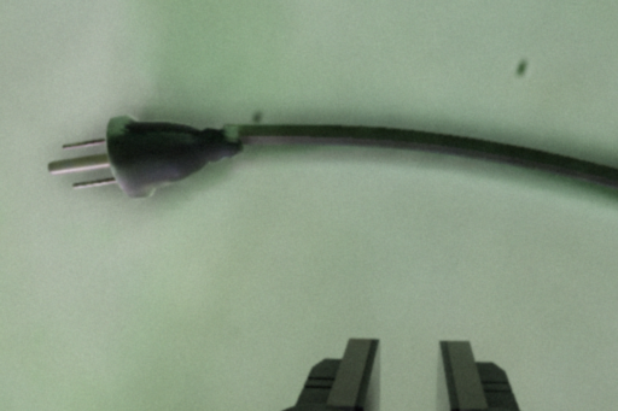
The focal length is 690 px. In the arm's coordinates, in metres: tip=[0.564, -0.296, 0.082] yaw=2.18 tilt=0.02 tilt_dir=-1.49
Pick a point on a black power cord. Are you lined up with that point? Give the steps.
Black power cord: pixel (155, 156)
Where the gripper would land: (417, 279)
Error right in the image ≈ -0.083 m
Error up in the image ≈ 0.043 m
Image right, in the arm's axes = (cos(yaw), sin(yaw)) = (cos(2.18), sin(2.18)) = (-0.572, 0.820)
Image up, in the arm's axes = (-sin(yaw), cos(yaw)) = (-0.820, -0.572)
Move = error right * image right + error up * image up = -0.083 * (-0.572, 0.820) + 0.043 * (-0.820, -0.572) = (0.012, -0.093) m
Goal = tip + move = (0.564, -0.296) + (0.012, -0.093) = (0.576, -0.389) m
Length of the move = sqrt(0.012^2 + (-0.093)^2) = 0.094 m
Lined up (within 0.02 m)? 0.094 >= 0.02, so no
